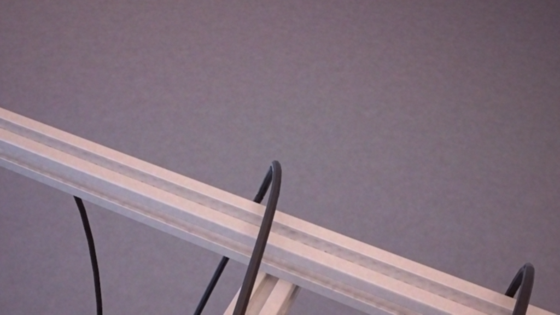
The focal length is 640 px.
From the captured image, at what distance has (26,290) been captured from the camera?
1.110 metres

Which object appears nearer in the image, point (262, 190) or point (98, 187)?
point (98, 187)

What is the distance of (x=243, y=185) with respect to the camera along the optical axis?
135.6 centimetres

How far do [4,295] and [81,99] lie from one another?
58.0 cm

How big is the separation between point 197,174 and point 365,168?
370 mm

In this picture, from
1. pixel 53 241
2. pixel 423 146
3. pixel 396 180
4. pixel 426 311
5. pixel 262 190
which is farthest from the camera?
pixel 423 146

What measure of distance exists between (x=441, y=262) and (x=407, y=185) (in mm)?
218

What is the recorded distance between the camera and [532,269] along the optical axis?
25.8 cm

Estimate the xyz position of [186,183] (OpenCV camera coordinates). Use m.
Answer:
(-0.043, 0.012, 0.295)

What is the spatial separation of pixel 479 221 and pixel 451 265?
0.151m

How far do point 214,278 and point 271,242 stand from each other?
14.2 cm

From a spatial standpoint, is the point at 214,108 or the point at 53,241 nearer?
the point at 53,241

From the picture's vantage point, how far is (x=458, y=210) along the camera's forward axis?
1.350 metres

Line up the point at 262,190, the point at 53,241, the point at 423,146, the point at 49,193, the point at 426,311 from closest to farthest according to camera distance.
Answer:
the point at 426,311, the point at 262,190, the point at 53,241, the point at 49,193, the point at 423,146

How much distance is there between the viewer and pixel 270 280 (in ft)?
0.949

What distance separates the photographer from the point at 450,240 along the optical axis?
128.1 cm

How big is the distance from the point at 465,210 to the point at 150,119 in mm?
736

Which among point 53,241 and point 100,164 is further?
point 53,241

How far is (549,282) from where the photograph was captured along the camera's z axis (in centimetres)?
121.9

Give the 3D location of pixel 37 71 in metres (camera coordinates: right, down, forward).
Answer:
(-0.609, -0.216, 1.617)

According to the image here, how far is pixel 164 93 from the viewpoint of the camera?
1.587 meters

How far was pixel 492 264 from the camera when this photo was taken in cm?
124.2

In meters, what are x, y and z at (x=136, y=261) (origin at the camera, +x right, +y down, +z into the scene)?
(-0.262, 0.190, 1.178)
